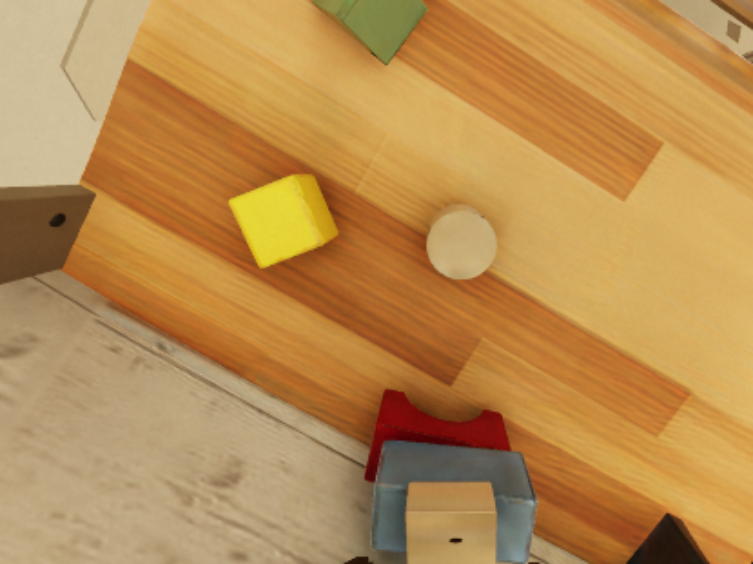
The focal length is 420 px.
Relative to the camera, the natural wood block seen at <440, 555> sits at a depth of 5 inches.
The natural wood cylinder seen at <456, 252> measures 1 inch across.
